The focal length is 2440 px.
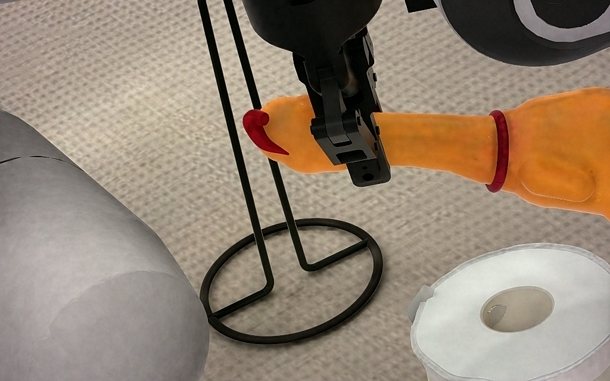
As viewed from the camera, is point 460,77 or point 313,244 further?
point 460,77

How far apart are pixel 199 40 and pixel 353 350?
0.428 metres

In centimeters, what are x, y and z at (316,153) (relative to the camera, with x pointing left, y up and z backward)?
(-0.6, 2.0, -135.8)

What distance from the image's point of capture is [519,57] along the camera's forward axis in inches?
37.22

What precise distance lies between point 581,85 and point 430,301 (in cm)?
36.9

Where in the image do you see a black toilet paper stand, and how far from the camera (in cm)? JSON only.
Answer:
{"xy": [305, 334], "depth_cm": 162.2}

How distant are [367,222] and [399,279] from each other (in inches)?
2.85

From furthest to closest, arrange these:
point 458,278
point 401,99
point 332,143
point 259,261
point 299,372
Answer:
point 401,99 → point 259,261 → point 299,372 → point 458,278 → point 332,143

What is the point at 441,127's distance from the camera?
1374mm

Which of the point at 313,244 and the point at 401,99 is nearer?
the point at 313,244

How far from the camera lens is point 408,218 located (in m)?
1.702

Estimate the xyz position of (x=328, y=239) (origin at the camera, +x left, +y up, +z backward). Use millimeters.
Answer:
(-16, -34, -1705)

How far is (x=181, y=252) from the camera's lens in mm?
1735

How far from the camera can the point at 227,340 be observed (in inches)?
64.76

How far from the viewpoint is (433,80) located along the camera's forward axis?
71.95 inches

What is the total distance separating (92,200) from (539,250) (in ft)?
1.426

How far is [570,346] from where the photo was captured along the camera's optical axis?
4.588 feet

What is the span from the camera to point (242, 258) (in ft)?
5.618
